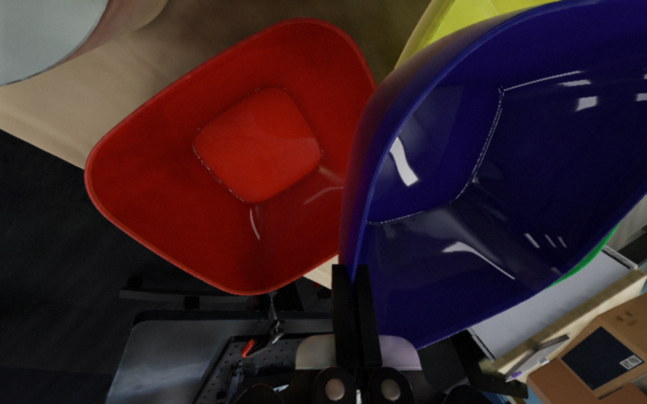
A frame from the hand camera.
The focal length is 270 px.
In the actual world, the surface at (234, 335) is how far from the red bowl near (240, 170) in centimeters?
Answer:
34.5 centimeters
Camera-to-red bowl near (240, 170) range in centimeters?
Answer:
26.9 centimeters
How much depth separates the surface at (476, 282) from the surface at (234, 335) in centimeters?
Answer:
25.9 centimeters
Which one is closer up, the surface at (243, 329) or the surface at (286, 365)?
Answer:
the surface at (243, 329)
Need to know the nearer one: the surface at (164, 355) or the surface at (336, 205).
Answer:
the surface at (336, 205)
For this image, is the surface at (394, 376) less than 10 centimeters away from the camera?
Answer:
yes
